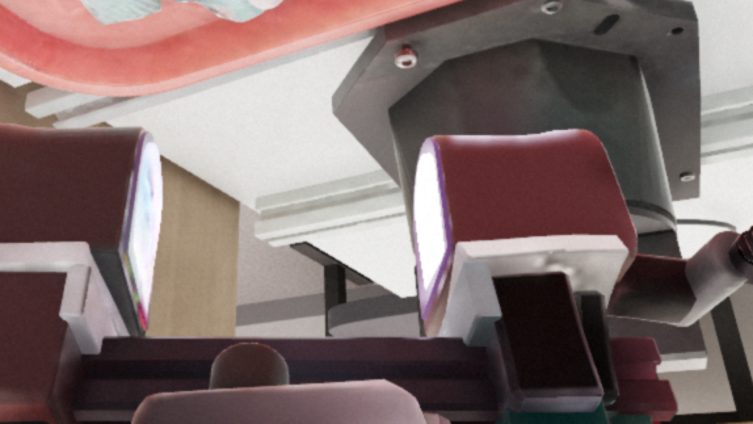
In image terms, is the surface at (350, 46) left of the end effector?
Answer:
No
What's the forward offset of the surface at (343, 24) from the fingertips along the tool axis? In cm, please.
Answer:
14.0 cm
How far to the side of the end effector does the surface at (343, 24) lie? In cm, please.
Answer:
2.1 cm to the right
In the approach direction, what's the distance between the fingertips and the surface at (350, 46)? In cm, please.
Answer:
20.1 cm
